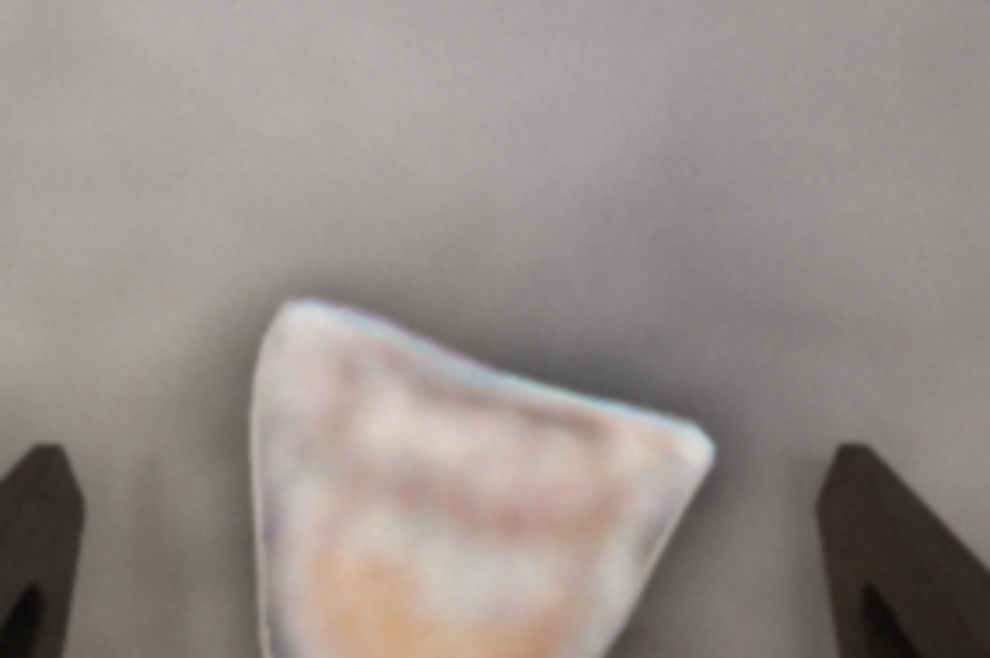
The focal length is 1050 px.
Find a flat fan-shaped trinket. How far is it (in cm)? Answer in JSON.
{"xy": [508, 519], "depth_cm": 14.9}
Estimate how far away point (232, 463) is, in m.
0.15
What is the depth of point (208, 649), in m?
0.16
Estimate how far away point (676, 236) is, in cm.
15.0
